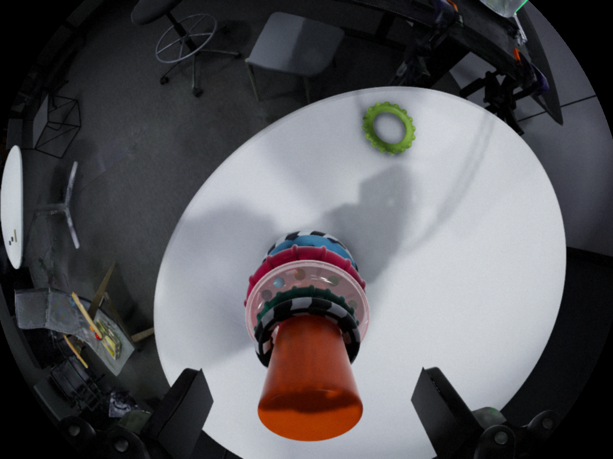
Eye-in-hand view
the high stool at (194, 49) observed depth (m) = 1.035
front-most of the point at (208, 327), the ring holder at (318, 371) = ring holder at (318, 371)
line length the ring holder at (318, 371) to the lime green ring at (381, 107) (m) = 0.261
